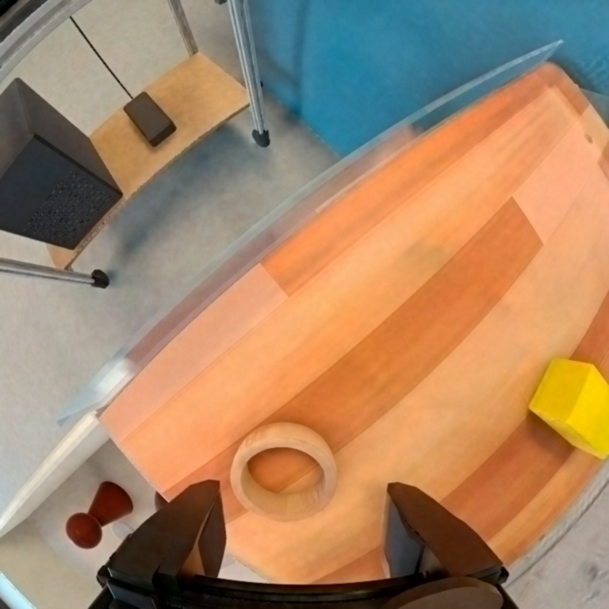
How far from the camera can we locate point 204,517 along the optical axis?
6.4 centimetres

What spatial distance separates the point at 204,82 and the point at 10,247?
2.704ft

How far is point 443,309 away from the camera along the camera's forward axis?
115mm

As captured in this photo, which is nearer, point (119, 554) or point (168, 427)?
point (119, 554)

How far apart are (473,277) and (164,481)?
0.166m

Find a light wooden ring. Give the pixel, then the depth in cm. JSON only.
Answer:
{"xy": [287, 434], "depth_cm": 9.9}

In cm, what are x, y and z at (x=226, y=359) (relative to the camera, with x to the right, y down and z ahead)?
(-3.0, 2.1, 11.3)

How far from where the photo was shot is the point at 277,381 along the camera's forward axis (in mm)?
113

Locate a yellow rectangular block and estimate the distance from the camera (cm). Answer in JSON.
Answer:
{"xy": [562, 385], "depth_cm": 9.9}

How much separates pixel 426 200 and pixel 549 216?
79 mm

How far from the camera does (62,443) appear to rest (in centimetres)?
11.0

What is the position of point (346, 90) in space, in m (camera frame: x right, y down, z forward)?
(0.075, -0.383, 0.440)

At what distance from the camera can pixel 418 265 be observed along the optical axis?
0.378ft

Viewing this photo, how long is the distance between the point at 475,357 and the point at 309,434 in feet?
0.255

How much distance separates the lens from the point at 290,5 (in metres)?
0.336

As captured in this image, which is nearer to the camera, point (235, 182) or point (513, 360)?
point (513, 360)

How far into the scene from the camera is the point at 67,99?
65.5 cm

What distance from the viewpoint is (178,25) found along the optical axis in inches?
15.64
